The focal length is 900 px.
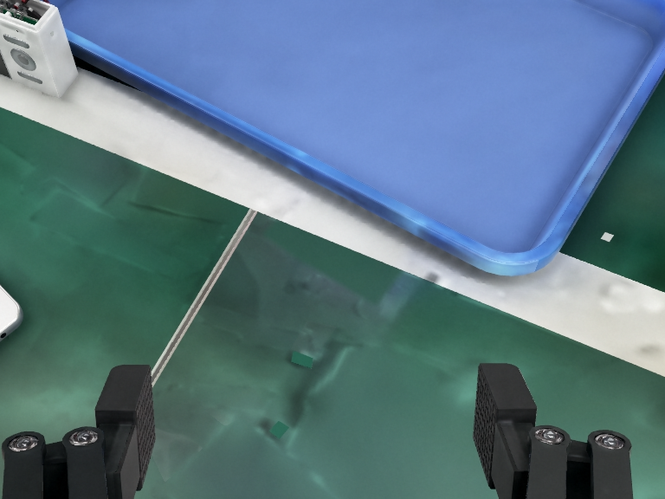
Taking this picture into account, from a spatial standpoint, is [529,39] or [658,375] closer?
[658,375]

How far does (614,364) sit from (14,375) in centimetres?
31.0

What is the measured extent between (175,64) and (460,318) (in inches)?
9.57

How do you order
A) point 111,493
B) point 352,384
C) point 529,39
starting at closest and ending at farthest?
point 111,493 < point 352,384 < point 529,39

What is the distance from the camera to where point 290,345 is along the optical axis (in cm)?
47.3

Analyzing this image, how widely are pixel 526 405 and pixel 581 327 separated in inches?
12.87

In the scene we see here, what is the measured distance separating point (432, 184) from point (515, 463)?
1.235 ft

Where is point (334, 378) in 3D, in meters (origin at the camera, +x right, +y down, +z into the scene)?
(0.001, 0.066, 0.465)

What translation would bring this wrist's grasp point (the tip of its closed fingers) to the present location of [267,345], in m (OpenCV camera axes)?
(-0.031, 0.018, 0.287)

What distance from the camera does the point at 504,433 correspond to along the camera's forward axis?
0.168 metres

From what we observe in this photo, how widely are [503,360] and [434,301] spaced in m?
0.048

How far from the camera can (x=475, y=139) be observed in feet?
1.793

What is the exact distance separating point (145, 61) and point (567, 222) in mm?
279

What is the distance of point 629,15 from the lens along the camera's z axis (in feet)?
1.976

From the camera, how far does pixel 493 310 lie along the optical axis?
0.487 meters

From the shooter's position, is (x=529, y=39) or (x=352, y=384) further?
(x=529, y=39)

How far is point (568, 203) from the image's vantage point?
492 mm

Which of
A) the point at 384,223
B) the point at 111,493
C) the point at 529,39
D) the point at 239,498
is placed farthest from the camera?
the point at 529,39

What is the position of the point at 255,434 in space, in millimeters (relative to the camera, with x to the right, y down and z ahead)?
(-38, 92, 448)

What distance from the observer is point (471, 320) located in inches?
19.04

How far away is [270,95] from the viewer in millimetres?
559

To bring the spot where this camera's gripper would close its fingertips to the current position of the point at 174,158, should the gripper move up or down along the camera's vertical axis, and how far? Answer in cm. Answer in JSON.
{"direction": "up", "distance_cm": 8.6}

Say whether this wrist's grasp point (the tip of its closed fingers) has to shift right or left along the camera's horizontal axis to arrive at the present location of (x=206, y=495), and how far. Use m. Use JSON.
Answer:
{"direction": "left", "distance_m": 0.057}

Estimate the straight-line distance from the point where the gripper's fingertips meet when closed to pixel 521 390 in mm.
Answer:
42

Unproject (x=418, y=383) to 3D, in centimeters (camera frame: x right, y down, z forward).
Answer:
(4.4, 6.8, 46.4)

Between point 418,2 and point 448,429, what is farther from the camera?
point 418,2

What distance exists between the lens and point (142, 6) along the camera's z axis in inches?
23.53
